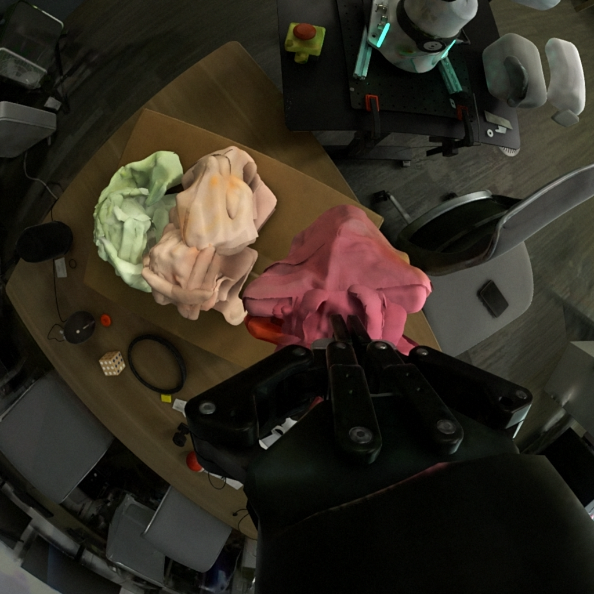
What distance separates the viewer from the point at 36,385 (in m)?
0.877

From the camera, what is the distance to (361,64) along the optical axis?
468 mm

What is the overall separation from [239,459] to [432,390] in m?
0.063

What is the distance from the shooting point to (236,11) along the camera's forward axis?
1008 mm

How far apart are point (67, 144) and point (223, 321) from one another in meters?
1.712

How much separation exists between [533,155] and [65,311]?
96.42 inches

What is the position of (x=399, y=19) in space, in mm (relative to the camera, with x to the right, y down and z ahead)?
(183, -494, 330)

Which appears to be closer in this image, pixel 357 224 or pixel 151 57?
pixel 357 224

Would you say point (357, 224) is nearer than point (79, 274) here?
Yes

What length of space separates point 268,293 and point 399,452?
140 millimetres

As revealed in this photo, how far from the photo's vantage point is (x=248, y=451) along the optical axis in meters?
0.076

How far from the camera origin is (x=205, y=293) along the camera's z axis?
36.7cm

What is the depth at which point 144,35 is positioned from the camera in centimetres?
102.1

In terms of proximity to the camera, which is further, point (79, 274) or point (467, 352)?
point (467, 352)

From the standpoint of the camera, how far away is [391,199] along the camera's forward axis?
4.064 ft

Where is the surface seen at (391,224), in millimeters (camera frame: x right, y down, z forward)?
(470, -360, 1378)

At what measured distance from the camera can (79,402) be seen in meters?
1.097
